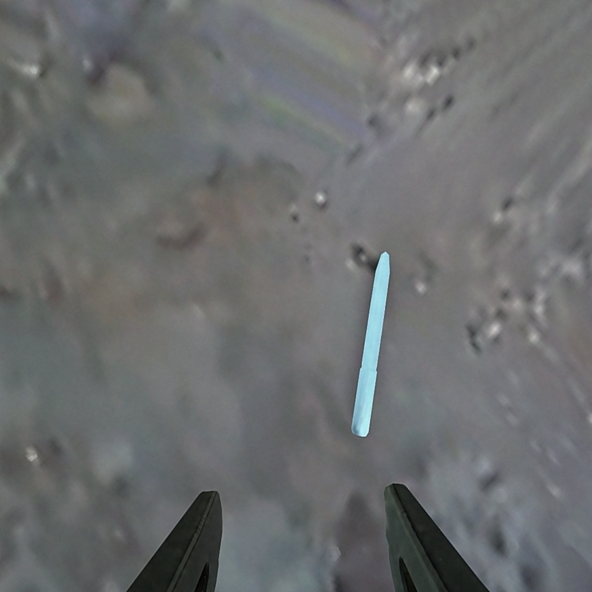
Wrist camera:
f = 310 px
To grasp the pale blue pen at x=383, y=277, the jaws have to slide right.
The gripper's remaining advance to be level with the pale blue pen at x=383, y=277 is 4.5in.
Pointing the fingers straight at pixel x=378, y=288 calls for a shift of 1.9in right and 1.0in up.
According to the wrist camera, the pale blue pen at x=383, y=277 sits relative to the claw's center line at 1.2in up.
The planar move that aligns the end effector with pixel x=374, y=332 is 1.7in right and 0.1in up.
The side-to-side move that centers the gripper on pixel x=370, y=366 is 1.6in right.
